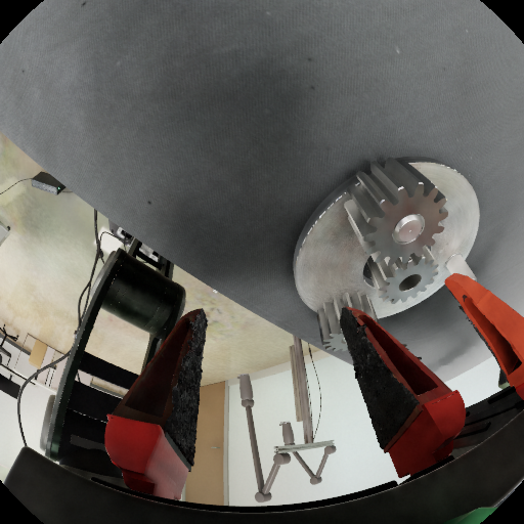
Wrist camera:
left/right shift for the spot at pixel (313,114)	0.6 in to the right
the spot at pixel (205,222) ahead of fingertips along the gripper's axis	1.3 in
left or right from the jaws to the spot at pixel (205,222)	left
required fingertip move to reach the spot at pixel (158,191)	2.2 in to the left, 2.2 in up and 1.0 in forward
